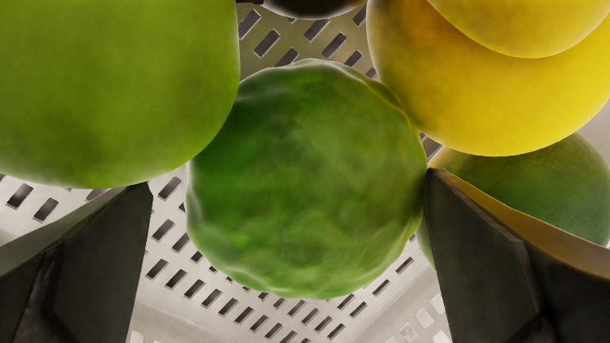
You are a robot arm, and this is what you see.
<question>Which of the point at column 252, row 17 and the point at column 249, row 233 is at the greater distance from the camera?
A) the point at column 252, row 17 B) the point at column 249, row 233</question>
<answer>A</answer>
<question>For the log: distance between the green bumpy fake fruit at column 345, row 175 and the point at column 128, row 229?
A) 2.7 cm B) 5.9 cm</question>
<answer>B</answer>
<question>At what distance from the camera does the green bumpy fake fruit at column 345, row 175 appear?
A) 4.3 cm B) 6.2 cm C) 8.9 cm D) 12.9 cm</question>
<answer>D</answer>
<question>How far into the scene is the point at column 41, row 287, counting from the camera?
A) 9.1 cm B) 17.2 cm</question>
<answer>A</answer>
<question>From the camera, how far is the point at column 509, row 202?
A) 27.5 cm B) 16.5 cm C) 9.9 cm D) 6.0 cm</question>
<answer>B</answer>
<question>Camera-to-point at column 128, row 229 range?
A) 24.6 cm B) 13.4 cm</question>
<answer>B</answer>
